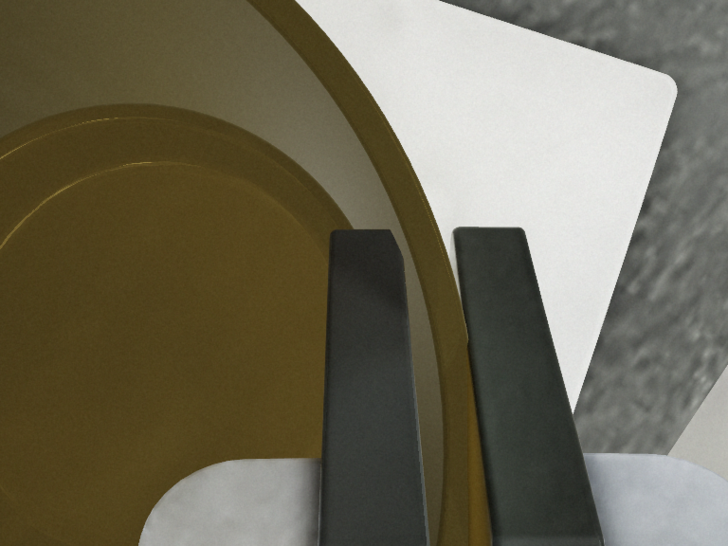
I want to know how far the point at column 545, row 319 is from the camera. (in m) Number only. 0.065
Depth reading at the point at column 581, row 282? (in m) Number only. 0.171
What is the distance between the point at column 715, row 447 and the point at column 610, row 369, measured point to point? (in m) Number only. 0.973
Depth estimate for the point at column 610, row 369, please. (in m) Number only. 0.188
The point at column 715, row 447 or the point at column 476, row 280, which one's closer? point at column 476, row 280
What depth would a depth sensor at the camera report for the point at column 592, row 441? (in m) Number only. 0.187
